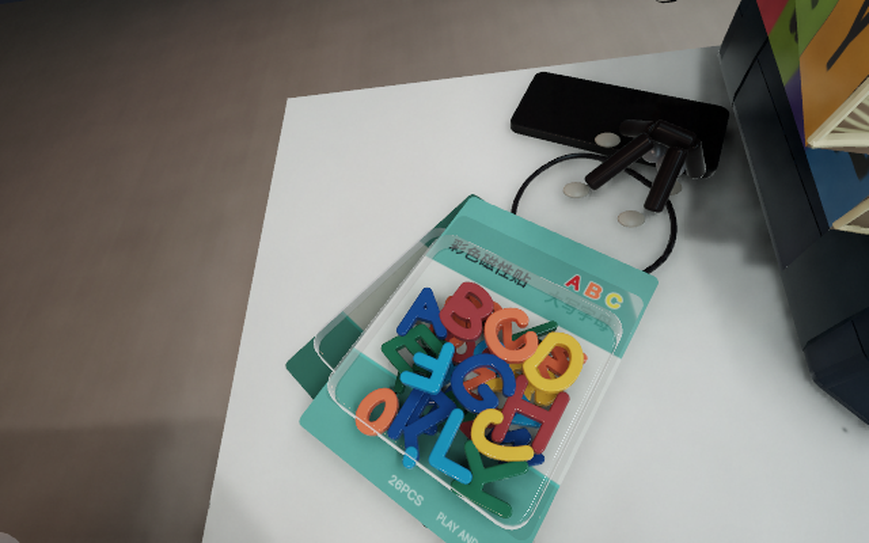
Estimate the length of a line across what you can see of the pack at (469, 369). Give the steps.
Physical size ≈ 18.7 cm
Endpoints: (403, 507), (540, 225)
Apparent size = sqrt((540 - 403)^2 + (507 - 225)^2) = 314 px
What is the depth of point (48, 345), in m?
1.18
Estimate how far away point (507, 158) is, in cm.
35.3
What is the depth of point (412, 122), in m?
0.39
